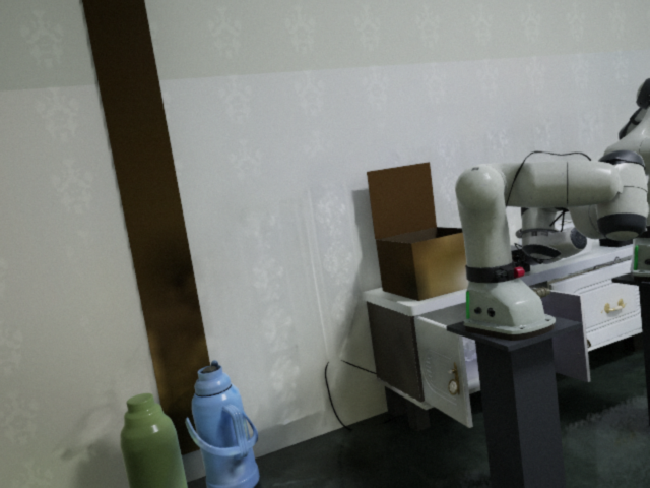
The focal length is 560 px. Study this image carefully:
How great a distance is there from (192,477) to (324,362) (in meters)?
0.572

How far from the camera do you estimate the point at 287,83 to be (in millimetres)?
1886

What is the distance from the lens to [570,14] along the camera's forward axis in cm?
242.7

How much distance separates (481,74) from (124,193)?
57.14 inches

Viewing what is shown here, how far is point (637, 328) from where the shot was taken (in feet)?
7.112

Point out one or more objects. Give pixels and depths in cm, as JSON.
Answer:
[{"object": "light blue thermos flask", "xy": [233, 471], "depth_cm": 165.4}, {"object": "cabinet door", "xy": [432, 342], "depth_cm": 169.3}, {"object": "brown cardboard box", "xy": [403, 192], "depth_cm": 200.9}, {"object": "green thermos flask", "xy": [149, 449], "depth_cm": 152.0}]

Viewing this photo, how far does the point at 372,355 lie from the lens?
81.49 inches

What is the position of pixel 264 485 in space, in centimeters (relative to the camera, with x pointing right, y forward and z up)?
(-18.6, 172.0, -74.4)

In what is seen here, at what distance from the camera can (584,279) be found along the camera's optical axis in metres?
2.035

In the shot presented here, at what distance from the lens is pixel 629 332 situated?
7.061 ft

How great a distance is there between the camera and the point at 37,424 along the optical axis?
63.76 inches

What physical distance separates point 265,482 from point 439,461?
54.1 cm

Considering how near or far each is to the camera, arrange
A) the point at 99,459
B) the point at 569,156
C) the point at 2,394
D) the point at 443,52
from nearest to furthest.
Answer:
1. the point at 2,394
2. the point at 99,459
3. the point at 443,52
4. the point at 569,156

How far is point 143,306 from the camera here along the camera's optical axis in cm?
171.9

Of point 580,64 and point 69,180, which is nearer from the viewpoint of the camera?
point 69,180

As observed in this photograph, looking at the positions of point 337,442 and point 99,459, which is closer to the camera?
point 99,459

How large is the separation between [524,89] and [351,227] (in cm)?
99.7

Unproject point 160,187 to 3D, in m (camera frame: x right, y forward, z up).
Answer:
(-0.506, 1.721, 0.174)
